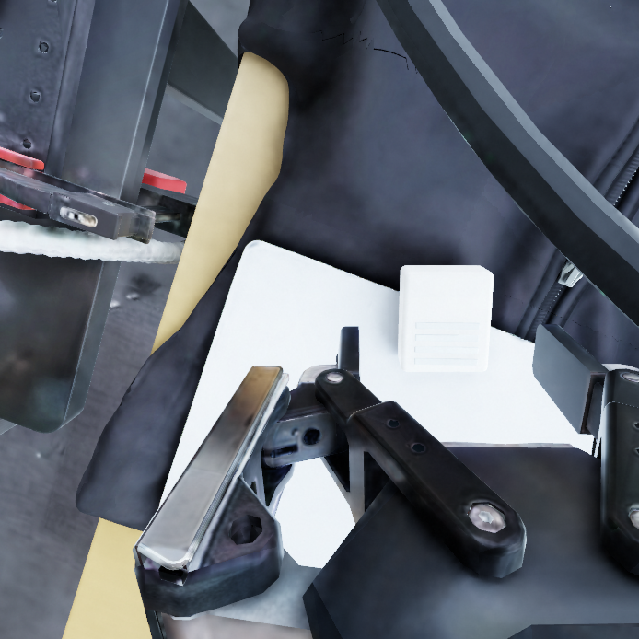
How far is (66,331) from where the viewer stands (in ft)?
0.87

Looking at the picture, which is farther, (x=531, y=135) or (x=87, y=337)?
(x=87, y=337)

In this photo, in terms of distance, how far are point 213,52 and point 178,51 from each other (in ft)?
0.25

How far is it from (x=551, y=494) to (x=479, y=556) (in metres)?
0.03

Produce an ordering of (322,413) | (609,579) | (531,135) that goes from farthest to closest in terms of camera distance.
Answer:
1. (322,413)
2. (609,579)
3. (531,135)

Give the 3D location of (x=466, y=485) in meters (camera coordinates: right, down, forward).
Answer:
(0.026, 0.029, 0.076)

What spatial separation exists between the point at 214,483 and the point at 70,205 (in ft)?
0.56

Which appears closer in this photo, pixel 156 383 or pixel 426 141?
pixel 426 141

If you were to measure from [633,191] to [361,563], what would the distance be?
0.22 meters

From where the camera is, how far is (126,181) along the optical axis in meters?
0.24

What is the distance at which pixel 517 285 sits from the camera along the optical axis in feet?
0.71

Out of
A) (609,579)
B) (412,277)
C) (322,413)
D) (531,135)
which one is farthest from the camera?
(412,277)

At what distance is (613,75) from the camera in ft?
0.59

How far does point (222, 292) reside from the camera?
0.789ft

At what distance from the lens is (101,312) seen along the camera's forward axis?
0.27m

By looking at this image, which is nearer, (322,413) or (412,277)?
(322,413)

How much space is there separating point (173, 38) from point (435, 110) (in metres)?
0.16

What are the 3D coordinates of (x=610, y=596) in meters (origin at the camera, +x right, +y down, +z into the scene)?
(0.043, 0.040, 0.065)

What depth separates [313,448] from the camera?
0.12m

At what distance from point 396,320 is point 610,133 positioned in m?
0.14

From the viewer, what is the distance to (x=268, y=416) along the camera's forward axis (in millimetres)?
105

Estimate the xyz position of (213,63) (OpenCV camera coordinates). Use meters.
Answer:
(-0.116, -0.283, 0.434)

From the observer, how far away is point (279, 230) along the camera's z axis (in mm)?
214
